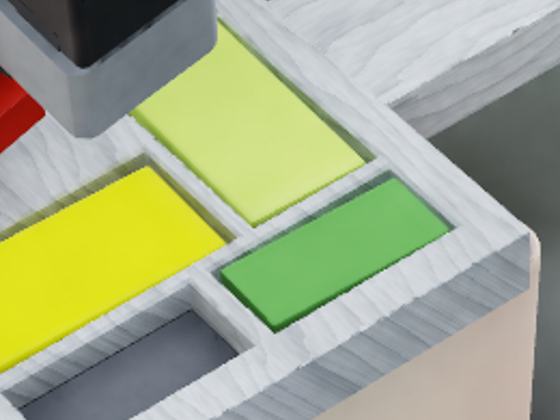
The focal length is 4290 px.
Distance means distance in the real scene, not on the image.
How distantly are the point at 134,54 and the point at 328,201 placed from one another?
0.136 meters

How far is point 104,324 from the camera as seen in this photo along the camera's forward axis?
0.834 m

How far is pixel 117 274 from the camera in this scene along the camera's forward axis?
844 mm

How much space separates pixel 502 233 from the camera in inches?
33.33

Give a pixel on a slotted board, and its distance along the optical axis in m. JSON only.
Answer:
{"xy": [166, 418], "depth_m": 0.816}

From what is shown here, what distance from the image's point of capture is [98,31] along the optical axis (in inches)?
28.06

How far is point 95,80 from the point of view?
0.722 m

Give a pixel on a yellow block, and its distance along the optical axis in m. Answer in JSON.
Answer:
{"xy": [108, 257], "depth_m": 0.848}

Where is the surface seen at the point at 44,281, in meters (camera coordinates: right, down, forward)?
(-0.046, 0.014, 0.844)

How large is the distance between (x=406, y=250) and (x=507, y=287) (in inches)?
0.90

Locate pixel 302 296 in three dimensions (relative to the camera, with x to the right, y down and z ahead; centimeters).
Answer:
(0.4, 1.7, 83.9)

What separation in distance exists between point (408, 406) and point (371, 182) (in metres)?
0.046

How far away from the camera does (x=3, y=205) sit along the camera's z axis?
857mm

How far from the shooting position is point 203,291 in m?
0.839

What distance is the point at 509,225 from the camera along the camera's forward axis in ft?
2.783
